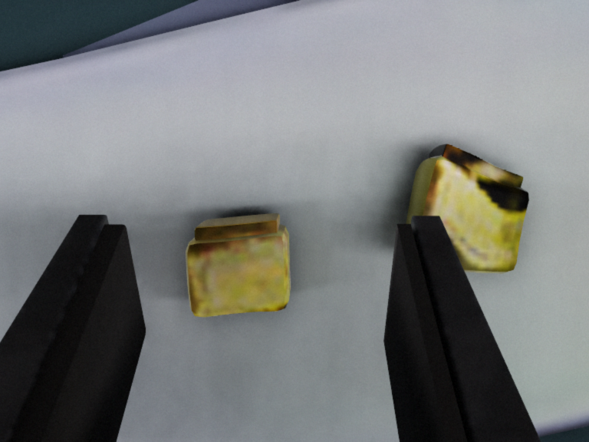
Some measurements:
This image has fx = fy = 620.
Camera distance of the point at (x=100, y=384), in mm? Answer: 80 mm from the camera.
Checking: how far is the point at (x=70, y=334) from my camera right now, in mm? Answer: Somewhere near 73 mm.
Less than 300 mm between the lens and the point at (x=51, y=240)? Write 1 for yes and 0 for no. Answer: 1
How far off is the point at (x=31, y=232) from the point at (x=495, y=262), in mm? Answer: It's about 117 mm.
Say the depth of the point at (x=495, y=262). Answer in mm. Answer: It's roughly 152 mm from the lens.
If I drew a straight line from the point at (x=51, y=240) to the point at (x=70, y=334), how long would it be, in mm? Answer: ~95 mm
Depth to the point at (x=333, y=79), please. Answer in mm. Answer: Close to 160 mm.
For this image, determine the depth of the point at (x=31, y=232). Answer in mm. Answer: The depth is 161 mm.
